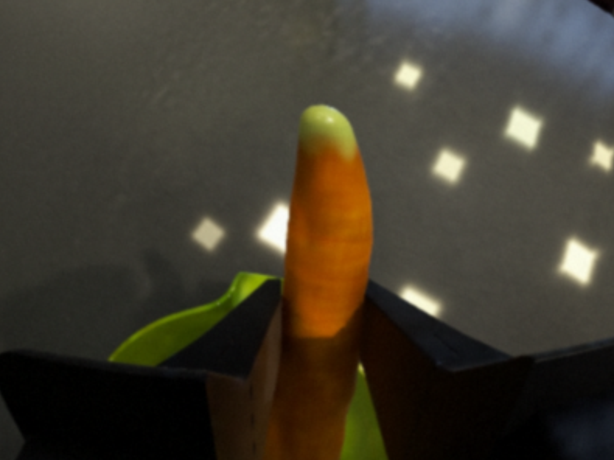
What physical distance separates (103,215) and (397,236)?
0.870 ft

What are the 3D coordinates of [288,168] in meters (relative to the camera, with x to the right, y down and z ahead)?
(-0.016, -0.054, 0.344)

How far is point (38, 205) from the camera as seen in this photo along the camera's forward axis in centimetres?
33.4

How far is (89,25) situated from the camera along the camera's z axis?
0.43 meters

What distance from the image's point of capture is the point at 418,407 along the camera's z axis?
0.216ft

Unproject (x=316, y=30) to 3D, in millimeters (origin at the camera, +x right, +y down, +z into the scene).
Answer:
(13, -227, 407)

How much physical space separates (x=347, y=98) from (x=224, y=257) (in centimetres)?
19.4

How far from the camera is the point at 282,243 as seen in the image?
0.32m

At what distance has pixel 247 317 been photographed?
80 mm

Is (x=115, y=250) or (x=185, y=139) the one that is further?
(x=185, y=139)

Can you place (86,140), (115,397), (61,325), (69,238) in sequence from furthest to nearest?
(86,140) > (69,238) > (61,325) > (115,397)

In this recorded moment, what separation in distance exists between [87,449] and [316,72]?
1.299 feet

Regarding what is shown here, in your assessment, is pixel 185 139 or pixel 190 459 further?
pixel 185 139

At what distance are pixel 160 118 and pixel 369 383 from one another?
35.2cm

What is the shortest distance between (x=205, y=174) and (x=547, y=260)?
12.72 inches

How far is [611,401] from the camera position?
3.9 centimetres

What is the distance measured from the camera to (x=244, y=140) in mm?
355

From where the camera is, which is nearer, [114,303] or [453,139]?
[114,303]

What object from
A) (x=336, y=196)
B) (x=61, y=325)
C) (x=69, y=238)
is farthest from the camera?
(x=69, y=238)

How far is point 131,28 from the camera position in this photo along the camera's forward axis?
0.42 m

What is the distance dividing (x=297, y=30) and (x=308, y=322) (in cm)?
40.1

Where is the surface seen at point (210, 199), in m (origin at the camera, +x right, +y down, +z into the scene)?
(-0.084, -0.026, 0.334)

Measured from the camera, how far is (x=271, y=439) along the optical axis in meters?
0.11
